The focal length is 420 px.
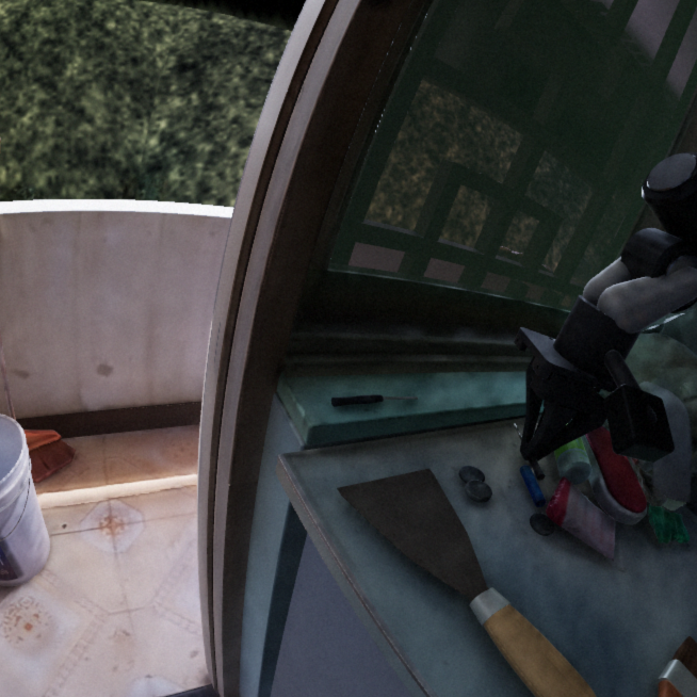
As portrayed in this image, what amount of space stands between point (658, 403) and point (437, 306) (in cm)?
27.2

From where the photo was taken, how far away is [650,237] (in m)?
0.253

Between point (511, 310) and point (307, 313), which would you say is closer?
point (307, 313)

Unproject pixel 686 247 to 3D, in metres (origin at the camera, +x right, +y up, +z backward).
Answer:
(0.232, 0.083, -0.226)

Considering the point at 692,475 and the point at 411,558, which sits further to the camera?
the point at 692,475

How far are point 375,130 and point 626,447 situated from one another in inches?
11.80

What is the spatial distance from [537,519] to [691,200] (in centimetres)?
25.9

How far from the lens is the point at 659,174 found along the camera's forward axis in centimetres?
23.6

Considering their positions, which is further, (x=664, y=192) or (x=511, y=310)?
(x=511, y=310)

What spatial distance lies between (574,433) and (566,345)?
0.240ft

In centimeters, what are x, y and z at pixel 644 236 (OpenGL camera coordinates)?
(21.8, 9.6, -26.0)

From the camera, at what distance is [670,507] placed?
0.318 metres

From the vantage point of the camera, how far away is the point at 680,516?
0.288 metres

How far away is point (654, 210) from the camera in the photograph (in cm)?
24.2

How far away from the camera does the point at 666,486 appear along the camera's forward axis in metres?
0.304

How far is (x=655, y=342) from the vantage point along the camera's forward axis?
46.0 centimetres

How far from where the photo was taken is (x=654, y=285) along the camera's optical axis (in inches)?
9.31
